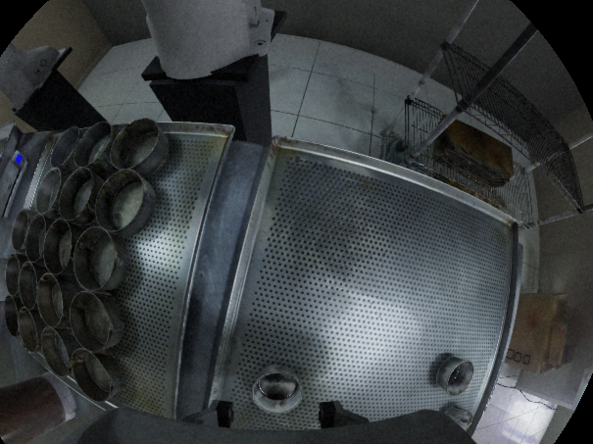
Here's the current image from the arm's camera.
<question>Say the move that gets the fingers lined up with the surface at 436,319. Answer in a sentence.</question>
<answer>In its own frame, the gripper should go toward the surface at 436,319 by 16.7cm right and 5.3cm up.</answer>
<question>How big is the sideways gap from the hand to the open metal cylinder at 85,370, and which way? Answer in a sentence.</question>
<answer>Seen from the wrist camera, the open metal cylinder at 85,370 is offset from the fingertips by 23.1cm left.</answer>
<question>Measure how far the small silver cup at 274,381 is from the gripper's fingertips. Answer in a sentence.</question>
<answer>Right now, the small silver cup at 274,381 is 4.6cm from the gripper tips.</answer>
<question>Along the tool's pointing axis, how far past the tip is the open metal cylinder at 85,370? Answer in a sentence.</question>
<answer>Along the gripper's pointing direction, the open metal cylinder at 85,370 lies ahead of the fingertips by 4.2cm.</answer>
<question>Approach-axis distance from fingertips to the surface at 436,319, please. Answer in a sentence.</question>
<answer>Measured along the approach axis, the fingertips are short of the surface at 436,319 by 4.6cm.</answer>
<question>Forward distance along the gripper's pointing direction, fingertips to the surface at 82,217? Answer in a sentence.</question>
<answer>The forward distance from the fingertips along the approach axis to the surface at 82,217 is 2.6cm.</answer>
<question>Which way and how far, horizontally and vertically, to line the fingers up with the surface at 97,216? Answer in a sentence.</question>
<answer>For the TCP to aim directly at the surface at 97,216, the required in-plane correction is 18.4cm left and 15.7cm up.</answer>
